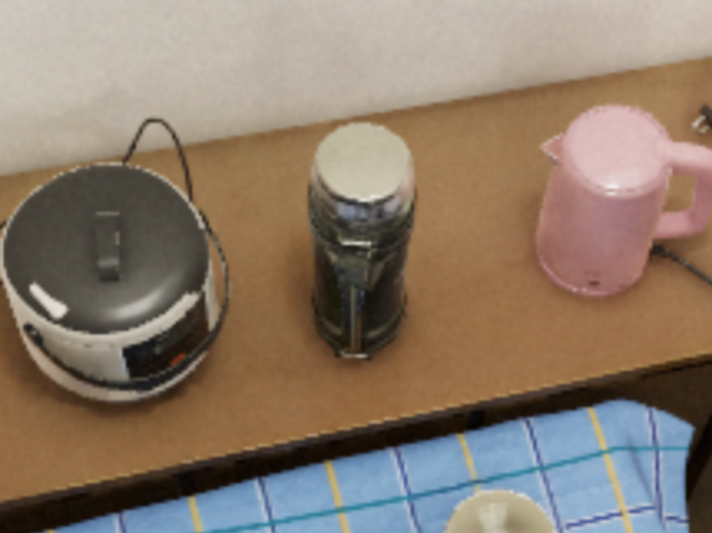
Prompt: What's the camera depth reading for the rice cooker seen at (144, 296)? (in cm) Digits only.
Response: 183

Prompt: camera to the dark green thermos seen at (365, 289) distance pls
(in cm) Digits only.
Response: 190

Prompt: Depth estimate for the surface at (71, 455), please. (in cm) Digits only.
Response: 197

